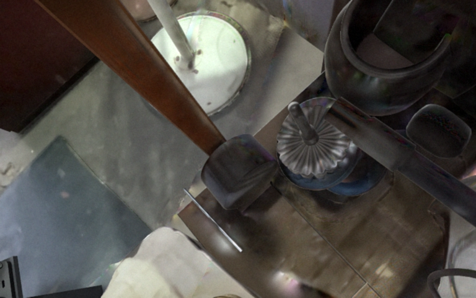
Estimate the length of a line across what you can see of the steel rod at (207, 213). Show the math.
Actual span ≈ 18.5 cm
Edge pixels: (183, 188), (241, 250)
Span in pixels = √((241 - 183)² + (250 - 188)²) = 85 px
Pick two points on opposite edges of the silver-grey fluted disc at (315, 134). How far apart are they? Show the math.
Actual span ≈ 11.7 cm
Edge pixels: (300, 174), (326, 108)
Span in pixels = √((326 - 300)² + (174 - 108)²) = 71 px
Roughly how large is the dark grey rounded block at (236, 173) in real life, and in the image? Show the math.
Actual span ≈ 12.7 cm
Edge pixels: (213, 195), (264, 147)
Span in pixels = √((264 - 213)² + (195 - 147)²) = 70 px
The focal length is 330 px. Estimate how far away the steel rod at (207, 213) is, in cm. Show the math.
Depth = focal length × actual span / span in pixels = 330 × 18.5 / 85 = 71.8 cm
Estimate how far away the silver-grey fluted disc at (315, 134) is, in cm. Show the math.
Depth = focal length × actual span / span in pixels = 330 × 11.7 / 71 = 54.4 cm
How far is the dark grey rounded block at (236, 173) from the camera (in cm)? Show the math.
Depth = focal length × actual span / span in pixels = 330 × 12.7 / 70 = 59.9 cm
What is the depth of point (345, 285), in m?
0.631
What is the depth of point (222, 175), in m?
0.571
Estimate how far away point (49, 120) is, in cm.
118.1
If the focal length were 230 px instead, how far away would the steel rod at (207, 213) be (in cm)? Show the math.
Depth = focal length × actual span / span in pixels = 230 × 18.5 / 85 = 50.1 cm
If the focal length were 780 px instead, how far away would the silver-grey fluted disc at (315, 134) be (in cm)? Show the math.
Depth = focal length × actual span / span in pixels = 780 × 11.7 / 71 = 128.5 cm
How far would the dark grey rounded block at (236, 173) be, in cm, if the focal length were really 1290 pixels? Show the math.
Depth = focal length × actual span / span in pixels = 1290 × 12.7 / 70 = 234.0 cm
